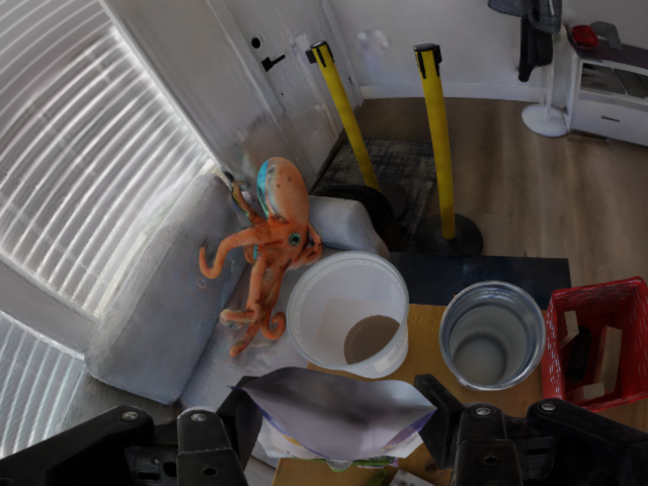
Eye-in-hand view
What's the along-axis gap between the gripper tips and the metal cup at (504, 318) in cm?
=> 16.5 cm
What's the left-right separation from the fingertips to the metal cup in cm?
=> Right 18.3 cm
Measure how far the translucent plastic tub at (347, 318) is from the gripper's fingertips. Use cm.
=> 28.0 cm
